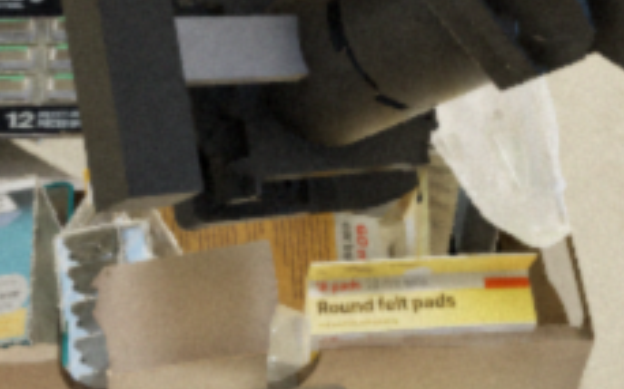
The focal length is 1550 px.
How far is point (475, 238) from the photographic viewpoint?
66.4cm

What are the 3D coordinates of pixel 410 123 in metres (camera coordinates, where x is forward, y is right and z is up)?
(0.556, 0.035, 0.025)

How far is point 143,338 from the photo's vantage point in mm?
534

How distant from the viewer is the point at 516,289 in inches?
21.73

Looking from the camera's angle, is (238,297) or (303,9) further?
(238,297)

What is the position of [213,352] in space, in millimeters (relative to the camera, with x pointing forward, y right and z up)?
(535, -34, -54)

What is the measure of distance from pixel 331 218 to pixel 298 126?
0.059 meters

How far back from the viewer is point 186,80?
47.5 centimetres

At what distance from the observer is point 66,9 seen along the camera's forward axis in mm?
483

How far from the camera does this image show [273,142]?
52.4cm

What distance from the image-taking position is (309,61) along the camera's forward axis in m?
0.497

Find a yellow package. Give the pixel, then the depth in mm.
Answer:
[420,308], 545 mm

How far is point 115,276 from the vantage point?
0.533 metres

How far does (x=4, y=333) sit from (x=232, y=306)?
89 millimetres

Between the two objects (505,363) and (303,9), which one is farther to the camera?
(505,363)

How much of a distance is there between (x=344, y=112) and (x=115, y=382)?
0.125 meters

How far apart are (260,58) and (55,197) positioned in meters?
0.188
